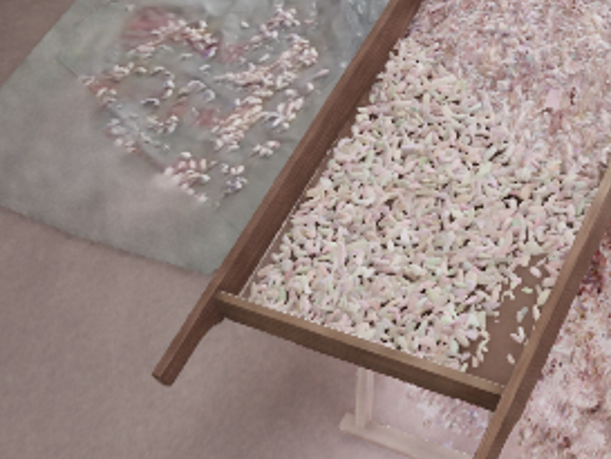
**Question:** I need to know which of the brown wooden tray seen at (x=518, y=388) and the point at (x=146, y=27) is farther from the camera.
**Answer:** The point at (x=146, y=27).

**Question:** Of the point at (x=529, y=285) and the point at (x=177, y=213), which sits deeper in the scene?
**Answer:** The point at (x=177, y=213).

**Question:** Identify the one closer to the camera: the point at (x=97, y=191) or the point at (x=569, y=54).
**Answer:** The point at (x=569, y=54).

**Question:** Does the point at (x=383, y=216) or the point at (x=198, y=75) sit farther from the camera?
**Answer:** The point at (x=198, y=75).

**Question:** For the log: distance between the brown wooden tray seen at (x=518, y=388) and the point at (x=529, y=285)? Answer in meters.
**Answer:** 0.19 m.

**Question:** Please give distance of the point at (x=569, y=54) from the point at (x=383, y=216). Answer in meters.
**Answer:** 0.41 m.

**Question:** Distance between the point at (x=177, y=213) and the point at (x=146, y=27) please
Answer in meters.
**Answer:** 0.59 m.

